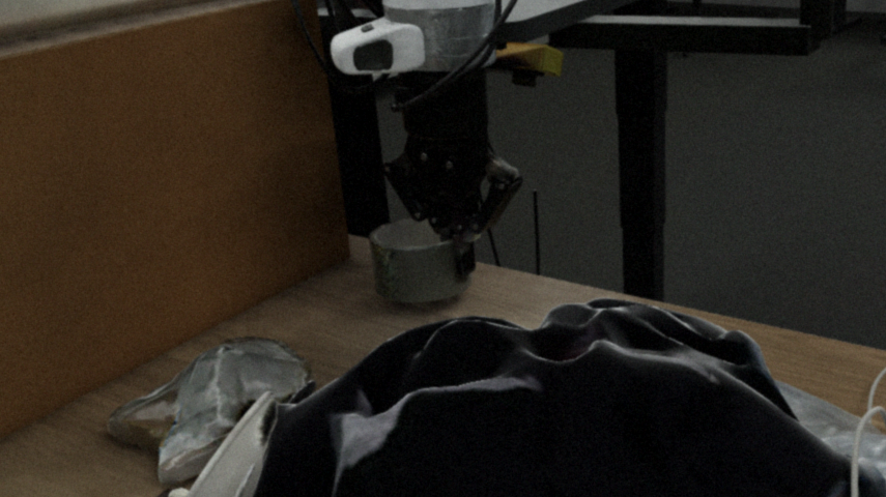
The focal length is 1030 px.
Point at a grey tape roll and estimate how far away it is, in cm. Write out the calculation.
Pixel: (395, 264)
Edges: (372, 265), (454, 255)
Size in the image = sqrt((454 - 372)^2 + (265 - 255)^2) = 83 px
True size: about 7.6 cm
Depth = focal length * true size / size in the image = 1030 * 7.6 / 83 = 94.3 cm
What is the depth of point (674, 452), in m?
0.46
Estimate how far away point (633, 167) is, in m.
2.15
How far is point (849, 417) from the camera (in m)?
0.63
